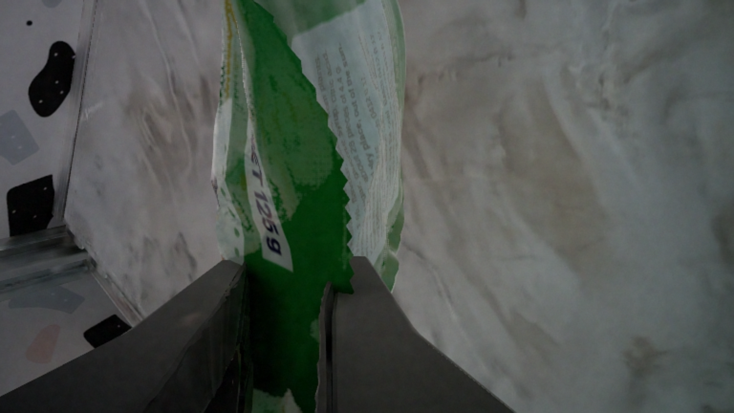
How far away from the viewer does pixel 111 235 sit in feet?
1.39

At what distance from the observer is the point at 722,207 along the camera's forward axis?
197 millimetres

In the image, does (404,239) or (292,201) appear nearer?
(292,201)

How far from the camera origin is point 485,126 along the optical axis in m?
0.24

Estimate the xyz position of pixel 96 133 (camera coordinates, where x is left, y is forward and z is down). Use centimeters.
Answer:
(15.2, 41.2, -4.1)

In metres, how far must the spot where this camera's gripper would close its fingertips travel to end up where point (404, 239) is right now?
0.17

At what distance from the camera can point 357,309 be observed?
7.8cm

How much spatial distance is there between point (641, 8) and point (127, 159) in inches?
11.17

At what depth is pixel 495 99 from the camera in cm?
23.7

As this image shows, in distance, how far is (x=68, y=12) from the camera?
42.1cm

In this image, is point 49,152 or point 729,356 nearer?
point 729,356

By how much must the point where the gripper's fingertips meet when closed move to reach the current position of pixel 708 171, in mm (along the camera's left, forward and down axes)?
(-102, 90, -20)

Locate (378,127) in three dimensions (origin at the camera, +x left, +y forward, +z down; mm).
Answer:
(-2, 124, -13)

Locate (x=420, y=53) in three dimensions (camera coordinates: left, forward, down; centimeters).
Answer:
(-1.9, 25.3, -5.3)

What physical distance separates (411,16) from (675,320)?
5.09 inches

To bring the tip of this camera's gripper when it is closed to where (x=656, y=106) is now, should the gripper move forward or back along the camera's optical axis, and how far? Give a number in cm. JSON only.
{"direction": "forward", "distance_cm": 9.6}

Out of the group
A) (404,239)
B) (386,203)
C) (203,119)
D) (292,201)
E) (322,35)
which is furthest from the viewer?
(203,119)

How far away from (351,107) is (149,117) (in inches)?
10.99

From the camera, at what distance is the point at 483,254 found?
252 millimetres

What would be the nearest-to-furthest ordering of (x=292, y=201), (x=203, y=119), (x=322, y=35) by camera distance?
(x=292, y=201) < (x=322, y=35) < (x=203, y=119)

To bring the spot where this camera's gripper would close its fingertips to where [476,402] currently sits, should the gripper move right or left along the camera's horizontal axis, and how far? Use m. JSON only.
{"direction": "right", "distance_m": 0.018}

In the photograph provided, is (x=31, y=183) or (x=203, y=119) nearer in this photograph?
(x=203, y=119)

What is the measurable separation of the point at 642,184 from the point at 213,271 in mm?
151

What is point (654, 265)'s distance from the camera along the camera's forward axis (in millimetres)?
212

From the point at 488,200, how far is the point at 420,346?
0.601 ft

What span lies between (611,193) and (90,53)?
29.9cm

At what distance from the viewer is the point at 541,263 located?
0.778 feet
